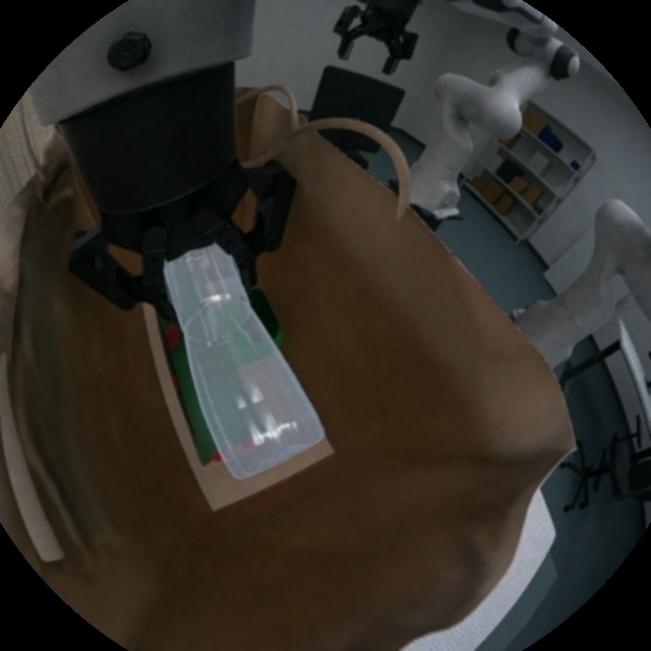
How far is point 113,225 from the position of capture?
3.55 inches

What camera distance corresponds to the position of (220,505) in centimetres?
20.7

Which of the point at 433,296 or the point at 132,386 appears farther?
the point at 132,386

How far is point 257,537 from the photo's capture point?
0.309 ft

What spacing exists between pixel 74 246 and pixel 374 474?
0.21 meters

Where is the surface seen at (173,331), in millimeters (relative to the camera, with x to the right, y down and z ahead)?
(-146, 5, 223)

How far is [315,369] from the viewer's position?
0.790ft

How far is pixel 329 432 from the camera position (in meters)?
0.28

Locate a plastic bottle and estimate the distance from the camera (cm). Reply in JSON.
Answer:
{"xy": [214, 303], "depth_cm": 15.5}

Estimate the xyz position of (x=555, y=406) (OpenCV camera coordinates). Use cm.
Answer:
(7.6, 2.7, 6.0)

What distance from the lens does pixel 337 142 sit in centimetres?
109.9

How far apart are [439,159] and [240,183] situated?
2.032ft

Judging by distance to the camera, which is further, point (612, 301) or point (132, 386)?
point (612, 301)

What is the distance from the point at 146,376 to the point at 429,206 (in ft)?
2.34

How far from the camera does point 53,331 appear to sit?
0.210ft

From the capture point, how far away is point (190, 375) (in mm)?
206

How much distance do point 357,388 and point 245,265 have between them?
0.378 feet

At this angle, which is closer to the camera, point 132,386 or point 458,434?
point 458,434
